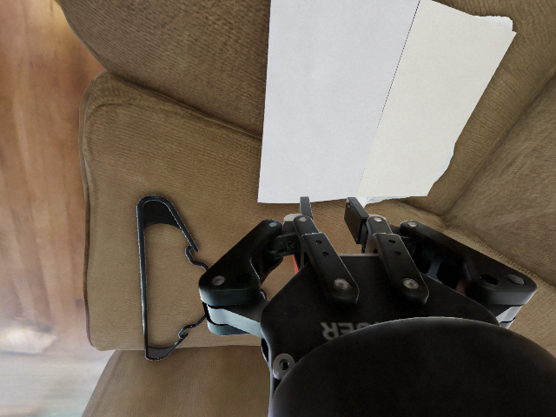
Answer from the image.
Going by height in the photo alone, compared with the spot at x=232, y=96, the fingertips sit lower.
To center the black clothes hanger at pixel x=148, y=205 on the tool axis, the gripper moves 0.218 m left and 0.040 m down.
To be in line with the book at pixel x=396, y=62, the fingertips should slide 0.088 m right.
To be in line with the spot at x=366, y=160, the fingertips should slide 0.076 m right.
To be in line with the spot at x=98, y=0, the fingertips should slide 0.207 m left.
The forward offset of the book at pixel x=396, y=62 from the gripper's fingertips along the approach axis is 0.119 m.
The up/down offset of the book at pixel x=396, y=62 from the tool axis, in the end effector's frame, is 0.122 m up.
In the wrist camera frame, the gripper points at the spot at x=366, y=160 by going up.
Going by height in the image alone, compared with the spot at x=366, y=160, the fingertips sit lower.
